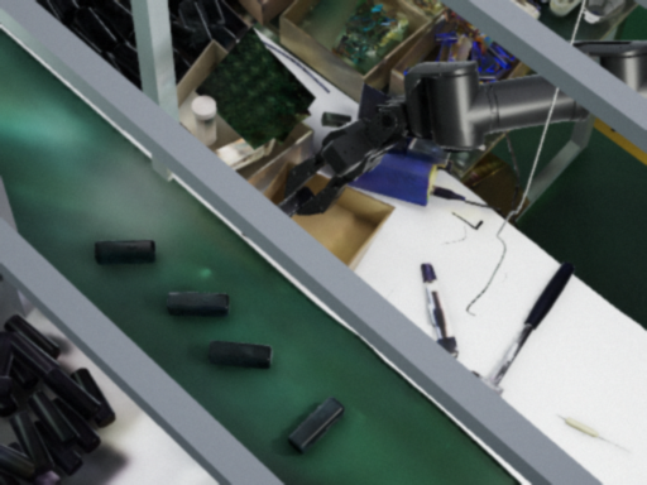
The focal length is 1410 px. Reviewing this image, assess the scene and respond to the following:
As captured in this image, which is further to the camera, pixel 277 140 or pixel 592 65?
pixel 277 140

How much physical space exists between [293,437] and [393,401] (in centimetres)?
17.4

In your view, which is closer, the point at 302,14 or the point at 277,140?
the point at 277,140

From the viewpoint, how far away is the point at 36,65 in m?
2.476

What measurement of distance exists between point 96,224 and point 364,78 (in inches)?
19.98

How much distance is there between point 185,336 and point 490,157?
35.30 inches

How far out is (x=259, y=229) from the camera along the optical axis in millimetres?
1275

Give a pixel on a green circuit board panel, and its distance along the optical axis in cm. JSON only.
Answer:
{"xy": [271, 97], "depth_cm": 234.4}

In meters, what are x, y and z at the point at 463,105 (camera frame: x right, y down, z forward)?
(0.202, -0.199, 2.043)

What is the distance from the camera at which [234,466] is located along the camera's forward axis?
1.158 meters

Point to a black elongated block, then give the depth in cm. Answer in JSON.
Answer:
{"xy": [142, 255], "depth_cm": 225.0}

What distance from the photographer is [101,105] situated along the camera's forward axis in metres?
1.365

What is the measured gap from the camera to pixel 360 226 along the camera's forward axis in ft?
7.570

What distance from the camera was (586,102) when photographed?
138.5 cm

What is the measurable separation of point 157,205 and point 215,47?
1.003 feet

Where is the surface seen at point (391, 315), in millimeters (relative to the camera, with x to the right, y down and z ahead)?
(59, 64, 1234)

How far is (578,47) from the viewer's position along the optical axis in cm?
208.2

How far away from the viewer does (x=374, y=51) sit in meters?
2.417
